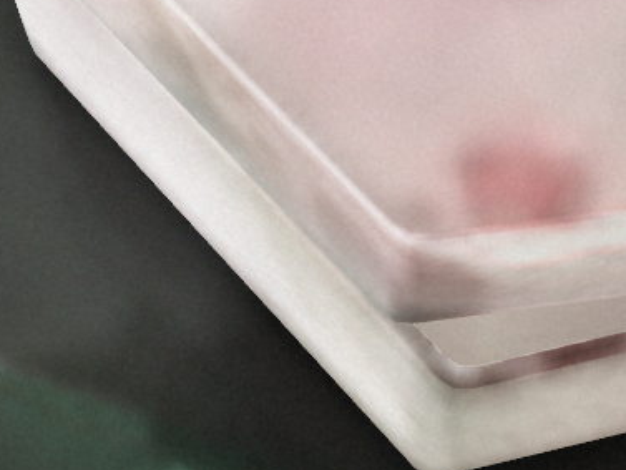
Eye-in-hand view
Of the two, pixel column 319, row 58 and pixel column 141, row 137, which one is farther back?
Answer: Pixel column 141, row 137.
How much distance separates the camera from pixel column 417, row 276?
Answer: 0.172 metres.
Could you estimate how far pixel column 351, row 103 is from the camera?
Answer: 0.165 metres.
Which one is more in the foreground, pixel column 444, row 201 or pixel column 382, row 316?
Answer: Pixel column 444, row 201.
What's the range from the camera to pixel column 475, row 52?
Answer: 0.167 metres.
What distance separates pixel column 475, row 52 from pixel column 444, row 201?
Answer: 0.014 metres.
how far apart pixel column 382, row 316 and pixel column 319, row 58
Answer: 0.032 metres.
